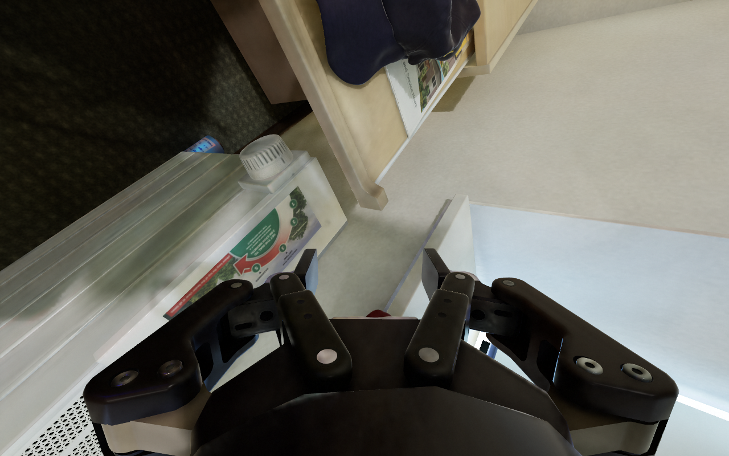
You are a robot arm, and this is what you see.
Could you work out the distance between pixel (667,182) and pixel (703,308)?
1) 6.0 inches 2) 1.7 inches 3) 3.2 inches 4) 11.4 inches
1) 6.0 inches
Do you think pixel (399,350) or pixel (254,130) is closer to the camera?
1) pixel (399,350) 2) pixel (254,130)
1) pixel (399,350)
If I'm looking through this camera, how far away is pixel (642,235)?
1) 12.1 inches 2) 7.1 inches 3) 20.6 inches 4) 4.2 inches
1) 12.1 inches
